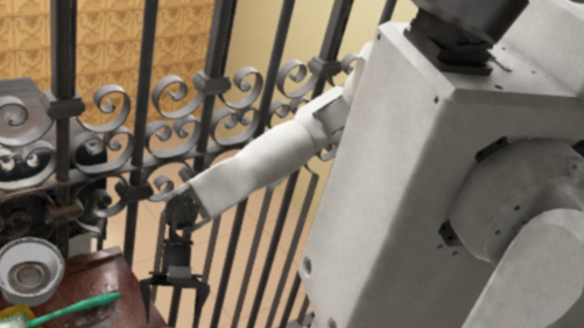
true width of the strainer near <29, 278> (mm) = 81
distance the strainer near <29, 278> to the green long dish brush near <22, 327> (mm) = 100
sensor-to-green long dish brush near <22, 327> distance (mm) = 1082
